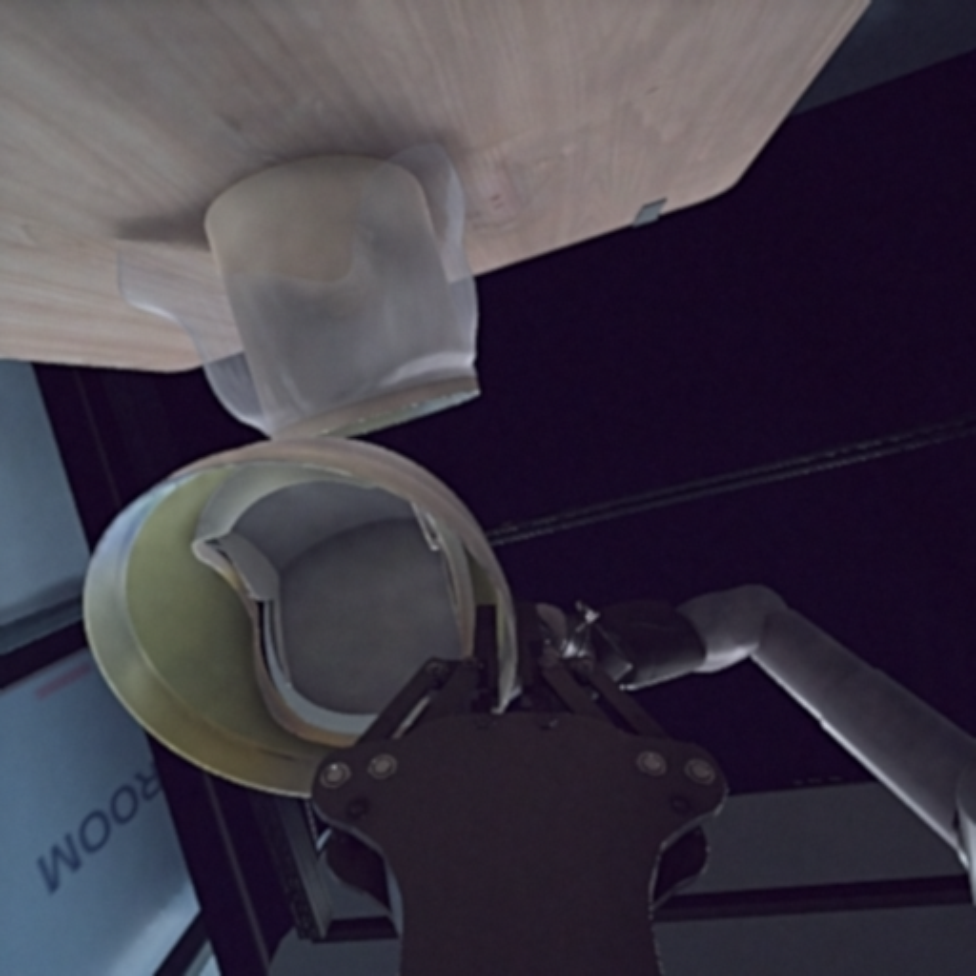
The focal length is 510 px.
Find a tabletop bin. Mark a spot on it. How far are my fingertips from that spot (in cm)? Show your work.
Where the fingertips would meet: at (505, 617), depth ≈ 18.2 cm
Tabletop bin: at (372, 250), depth ≈ 23.9 cm
Ahead = object depth - fingertip depth = 23.9 - 18.2 = 5.7 cm
Right of the fingertips ≈ -6.0 cm
Down from the fingertips ≈ -15.6 cm
Total distance = sqrt(ahead^2 + right^2 + down^2) = sqrt(5.7^2 + (-6.0)^2 + (-15.6)^2) = 17.7 cm
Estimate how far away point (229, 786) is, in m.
1.48
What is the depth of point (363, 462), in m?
0.15
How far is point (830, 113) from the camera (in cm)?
127.8
